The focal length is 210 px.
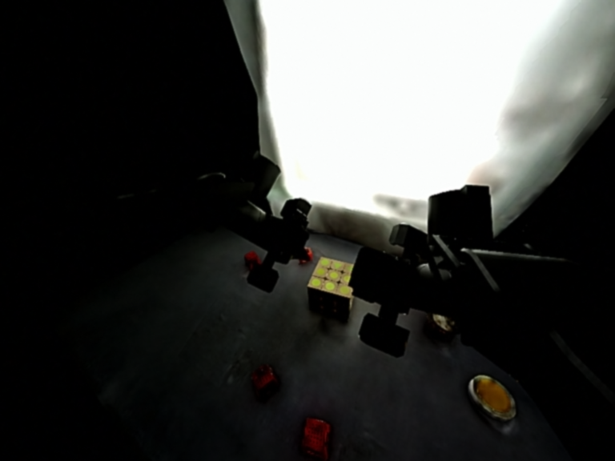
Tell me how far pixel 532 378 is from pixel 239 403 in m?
0.39

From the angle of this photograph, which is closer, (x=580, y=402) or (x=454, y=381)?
(x=580, y=402)

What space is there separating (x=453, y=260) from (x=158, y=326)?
568mm

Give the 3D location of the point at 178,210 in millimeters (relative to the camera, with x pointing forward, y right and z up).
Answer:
(239, -151, 23)

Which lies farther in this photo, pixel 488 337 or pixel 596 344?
pixel 488 337

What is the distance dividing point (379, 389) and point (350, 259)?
0.994ft

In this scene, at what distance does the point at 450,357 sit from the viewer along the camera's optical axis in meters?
0.38

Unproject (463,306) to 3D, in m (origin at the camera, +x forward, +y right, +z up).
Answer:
(0.139, 0.106, -0.052)

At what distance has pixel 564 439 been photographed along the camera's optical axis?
0.273 ft

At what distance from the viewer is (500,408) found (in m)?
0.30

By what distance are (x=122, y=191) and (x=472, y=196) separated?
34.1cm

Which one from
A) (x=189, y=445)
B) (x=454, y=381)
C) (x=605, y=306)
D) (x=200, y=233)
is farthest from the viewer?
(x=200, y=233)

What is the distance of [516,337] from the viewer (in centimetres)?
10.6

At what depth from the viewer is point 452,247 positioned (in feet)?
0.59

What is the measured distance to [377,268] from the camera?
266mm

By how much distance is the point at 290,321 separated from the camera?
1.474 feet

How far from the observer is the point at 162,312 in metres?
0.48
